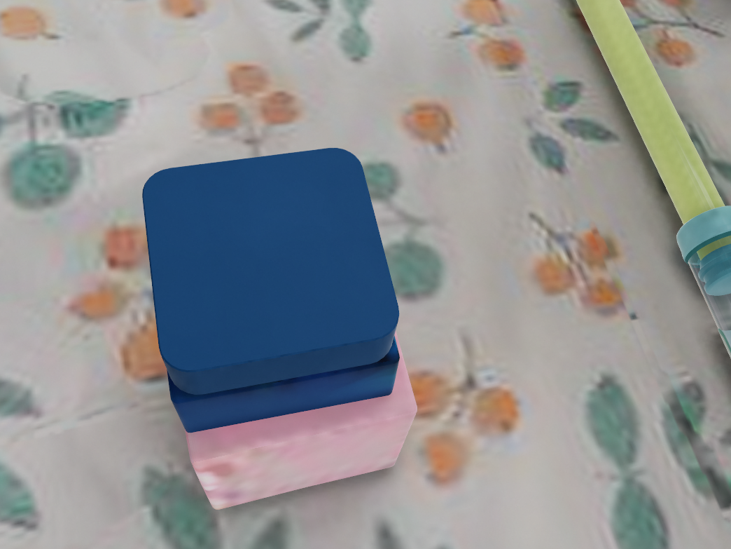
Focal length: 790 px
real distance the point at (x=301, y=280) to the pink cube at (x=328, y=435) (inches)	2
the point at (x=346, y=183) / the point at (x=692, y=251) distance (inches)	7
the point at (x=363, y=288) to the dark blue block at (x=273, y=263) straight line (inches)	1
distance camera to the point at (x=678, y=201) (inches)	14
